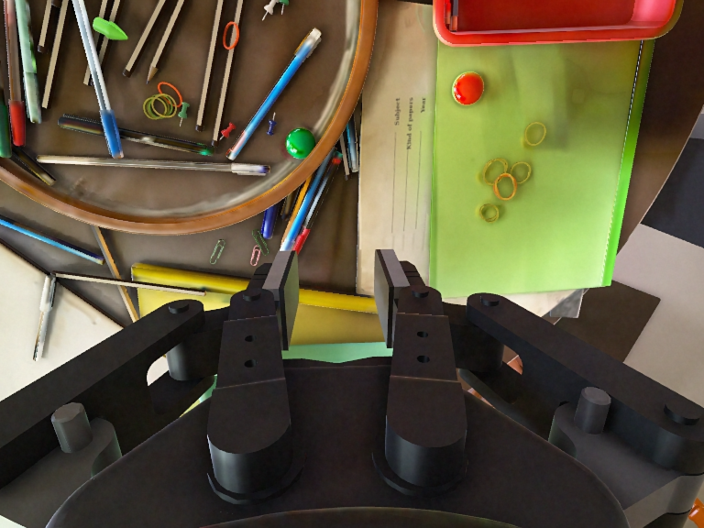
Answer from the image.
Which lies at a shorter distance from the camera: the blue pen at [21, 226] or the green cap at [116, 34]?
the green cap

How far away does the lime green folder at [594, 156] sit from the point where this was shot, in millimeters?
429 millimeters

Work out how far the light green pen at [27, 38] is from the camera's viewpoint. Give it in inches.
14.3 inches

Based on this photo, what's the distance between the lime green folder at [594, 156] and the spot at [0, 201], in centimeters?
64.2 centimeters

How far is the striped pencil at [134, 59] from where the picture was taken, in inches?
14.7 inches

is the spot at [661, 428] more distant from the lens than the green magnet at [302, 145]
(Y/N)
N

